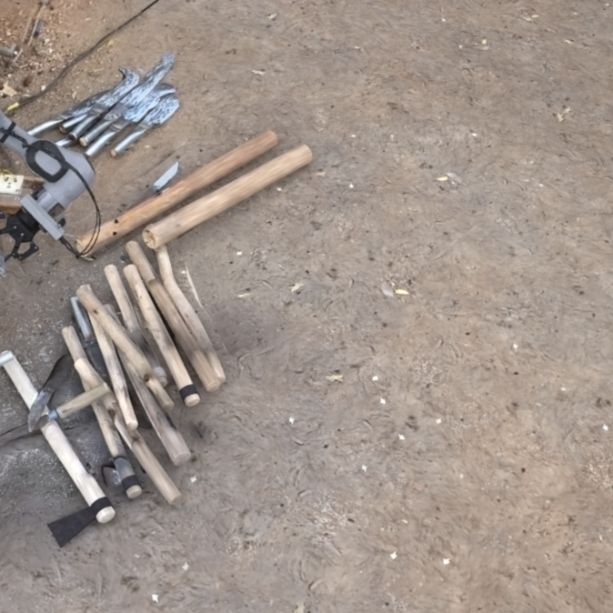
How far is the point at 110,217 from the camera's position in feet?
9.791

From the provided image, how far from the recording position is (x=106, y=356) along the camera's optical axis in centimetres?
250.1

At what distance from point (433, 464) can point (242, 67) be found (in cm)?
188.7

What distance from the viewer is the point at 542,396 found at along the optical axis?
2688 millimetres

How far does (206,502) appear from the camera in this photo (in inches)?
91.63

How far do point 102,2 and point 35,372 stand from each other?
1.908m

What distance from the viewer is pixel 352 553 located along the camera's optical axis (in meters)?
2.281

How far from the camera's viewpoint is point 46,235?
2898mm

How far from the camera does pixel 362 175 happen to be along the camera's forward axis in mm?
3266

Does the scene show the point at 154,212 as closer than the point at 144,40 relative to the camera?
Yes

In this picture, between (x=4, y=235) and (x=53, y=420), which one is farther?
(x=4, y=235)

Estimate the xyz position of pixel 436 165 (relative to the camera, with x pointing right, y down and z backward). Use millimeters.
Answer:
(471, -511, -3346)

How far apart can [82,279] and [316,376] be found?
787 millimetres

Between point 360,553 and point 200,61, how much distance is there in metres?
2.157

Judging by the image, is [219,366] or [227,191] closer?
[219,366]

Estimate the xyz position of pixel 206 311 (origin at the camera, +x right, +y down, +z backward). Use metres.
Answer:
(-0.305, 0.015, -2.752)

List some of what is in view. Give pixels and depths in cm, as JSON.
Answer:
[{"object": "long wooden pole", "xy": [170, 199], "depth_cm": 299.2}, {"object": "wooden stick", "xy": [179, 327], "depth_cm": 262.3}]

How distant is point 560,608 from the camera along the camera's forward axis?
2247 millimetres
